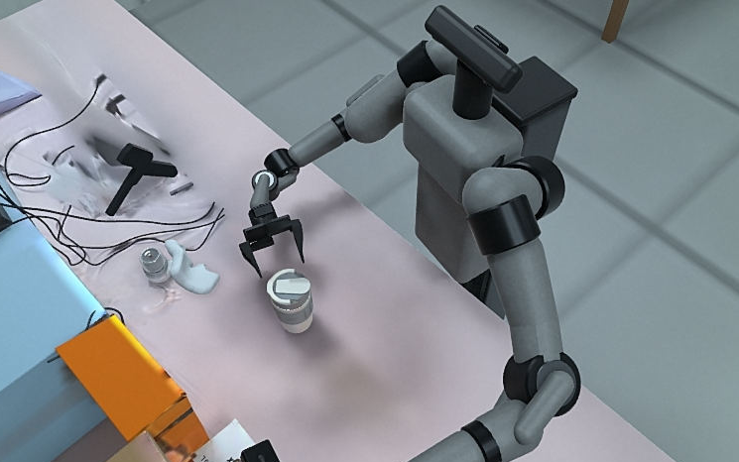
Does the spot at pixel x=15, y=355 appear closer to the camera than the pale grey cloth at pixel x=192, y=277 in this picture? Reply YES or NO. Answer: YES
Does the spot at pixel x=639, y=171 appear closer to the camera than the spot at pixel x=130, y=340 in this picture? Reply YES or NO. Answer: NO
Does the spot at pixel x=200, y=283 appear closer to the camera than the spot at pixel x=443, y=194 in this picture? Reply YES or NO. Answer: NO
From the camera, how far is the orange shoe box at pixel x=124, y=366 in cm? Just the number. Answer: 99.9
Along the viewing direction, how far away is the spot at pixel x=227, y=433 in cm? Just the number. Answer: 112.5
